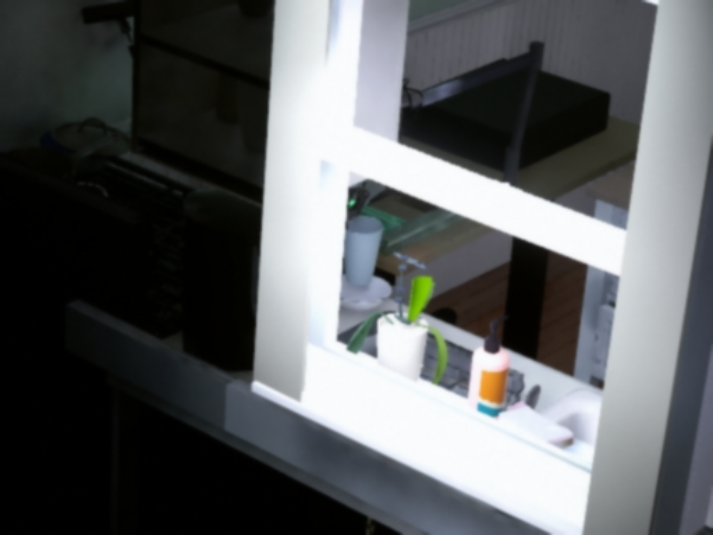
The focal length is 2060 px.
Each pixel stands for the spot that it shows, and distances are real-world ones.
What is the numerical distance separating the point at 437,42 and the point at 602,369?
1.336m

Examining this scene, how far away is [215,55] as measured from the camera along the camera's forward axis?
143.35 inches

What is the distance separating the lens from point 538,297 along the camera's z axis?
576.5 centimetres

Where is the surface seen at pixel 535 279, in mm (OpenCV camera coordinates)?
(496, 33, 5720)

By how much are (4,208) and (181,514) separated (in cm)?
73.6

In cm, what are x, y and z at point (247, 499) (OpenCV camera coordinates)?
(-20.9, 44.4, 395.2)

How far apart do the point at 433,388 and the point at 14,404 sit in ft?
4.125

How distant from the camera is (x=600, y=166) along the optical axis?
527.9 cm

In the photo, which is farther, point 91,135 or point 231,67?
point 91,135

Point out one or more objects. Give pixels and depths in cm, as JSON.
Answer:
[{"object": "pink soap bottle", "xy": [490, 403], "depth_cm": 340.0}, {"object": "potted plant", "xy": [408, 350], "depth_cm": 347.0}]

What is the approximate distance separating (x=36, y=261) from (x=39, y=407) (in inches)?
13.47

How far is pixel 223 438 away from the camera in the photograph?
12.809 feet

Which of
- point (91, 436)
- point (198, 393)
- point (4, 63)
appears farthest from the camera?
point (4, 63)

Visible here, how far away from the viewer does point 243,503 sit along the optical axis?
3.964 metres

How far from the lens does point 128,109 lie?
5128 millimetres

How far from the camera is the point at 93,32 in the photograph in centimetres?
494.1

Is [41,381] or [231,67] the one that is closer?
[231,67]

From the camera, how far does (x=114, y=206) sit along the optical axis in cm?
407.6
